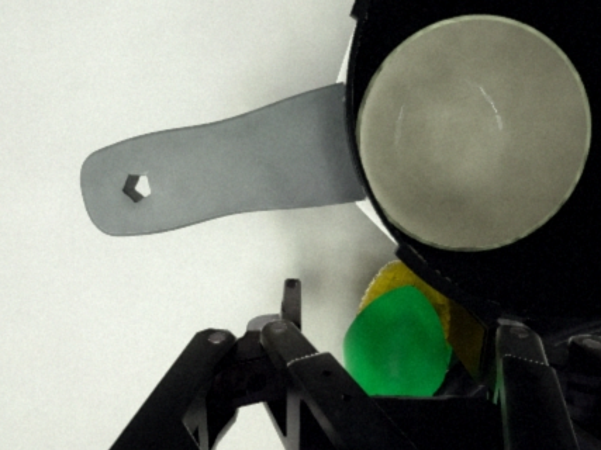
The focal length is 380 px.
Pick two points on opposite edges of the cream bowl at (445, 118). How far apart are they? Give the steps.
Actual size ~ 8.2 cm
Edges: (423, 29), (526, 234)
Size in the image = sqrt((526 - 423)**2 + (234 - 29)**2) = 229 px
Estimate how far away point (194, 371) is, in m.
0.10
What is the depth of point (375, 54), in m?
0.17
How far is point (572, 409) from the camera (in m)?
0.11
